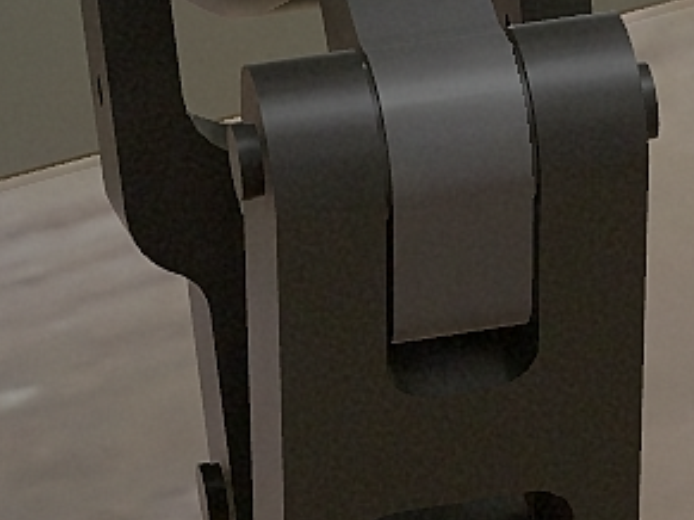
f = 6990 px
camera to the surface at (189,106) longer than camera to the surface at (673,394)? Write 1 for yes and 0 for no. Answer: 1
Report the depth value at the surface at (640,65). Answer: approx. 445 mm
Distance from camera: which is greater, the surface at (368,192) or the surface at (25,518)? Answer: the surface at (25,518)
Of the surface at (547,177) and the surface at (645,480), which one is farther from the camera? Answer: the surface at (645,480)
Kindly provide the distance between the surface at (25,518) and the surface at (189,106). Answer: approx. 1135 mm
